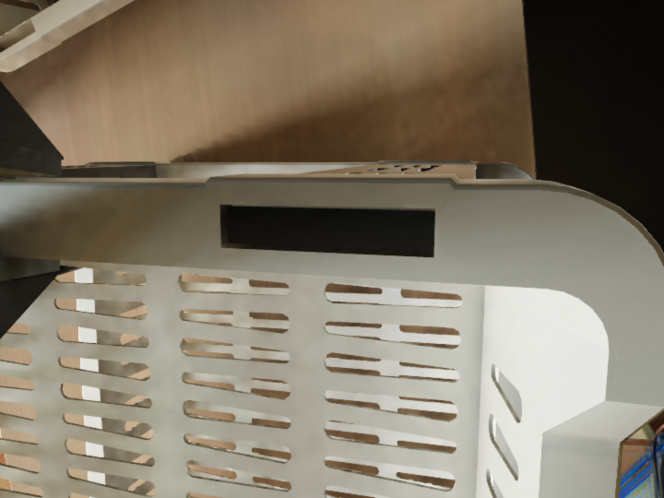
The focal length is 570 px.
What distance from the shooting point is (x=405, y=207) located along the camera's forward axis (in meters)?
0.10

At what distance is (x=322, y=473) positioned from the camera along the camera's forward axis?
20.3 centimetres

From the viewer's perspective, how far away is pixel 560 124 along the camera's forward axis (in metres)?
0.85

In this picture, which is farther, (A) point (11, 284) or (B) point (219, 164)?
(B) point (219, 164)

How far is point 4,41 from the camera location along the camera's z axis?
0.38m

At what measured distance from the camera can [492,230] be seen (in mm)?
100

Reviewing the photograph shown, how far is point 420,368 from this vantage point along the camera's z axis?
1.315 ft

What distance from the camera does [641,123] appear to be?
32.61 inches

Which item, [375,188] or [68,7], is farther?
[68,7]

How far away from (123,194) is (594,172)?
85.4 cm

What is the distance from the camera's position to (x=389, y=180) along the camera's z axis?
103mm

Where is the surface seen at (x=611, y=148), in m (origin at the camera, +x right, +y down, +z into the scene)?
(0.395, -0.144, 0.842)

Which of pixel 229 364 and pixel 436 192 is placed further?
pixel 229 364

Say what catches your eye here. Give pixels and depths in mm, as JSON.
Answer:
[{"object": "white basket", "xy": [545, 271], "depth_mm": 99}]

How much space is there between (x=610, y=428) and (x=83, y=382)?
0.19 meters

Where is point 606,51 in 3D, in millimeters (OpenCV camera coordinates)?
(380, -276, 824)
